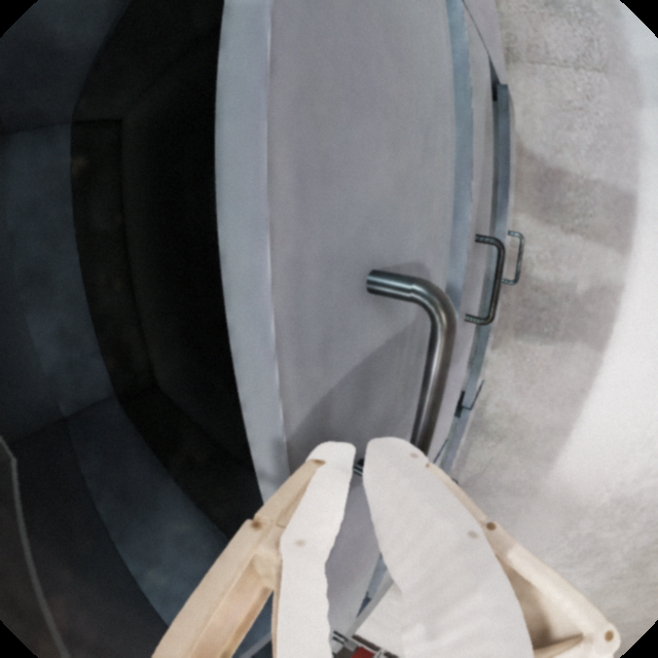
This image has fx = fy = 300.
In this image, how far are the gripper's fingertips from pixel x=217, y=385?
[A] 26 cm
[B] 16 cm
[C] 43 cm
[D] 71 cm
[A]
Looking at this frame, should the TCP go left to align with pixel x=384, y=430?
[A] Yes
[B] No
[B]
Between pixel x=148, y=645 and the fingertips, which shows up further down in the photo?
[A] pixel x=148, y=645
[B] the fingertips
[A]
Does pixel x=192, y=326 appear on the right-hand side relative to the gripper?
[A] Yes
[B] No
[B]
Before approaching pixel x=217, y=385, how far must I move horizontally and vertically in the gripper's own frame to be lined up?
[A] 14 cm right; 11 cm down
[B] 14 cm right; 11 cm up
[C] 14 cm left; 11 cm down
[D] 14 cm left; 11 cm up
[C]
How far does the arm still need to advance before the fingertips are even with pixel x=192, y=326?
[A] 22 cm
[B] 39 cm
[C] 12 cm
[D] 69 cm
[A]
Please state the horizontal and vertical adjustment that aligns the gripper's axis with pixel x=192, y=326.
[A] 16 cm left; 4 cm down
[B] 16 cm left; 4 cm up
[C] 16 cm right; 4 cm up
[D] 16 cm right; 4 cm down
[A]
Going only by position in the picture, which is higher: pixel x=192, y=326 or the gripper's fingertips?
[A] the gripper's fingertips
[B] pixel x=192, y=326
[B]
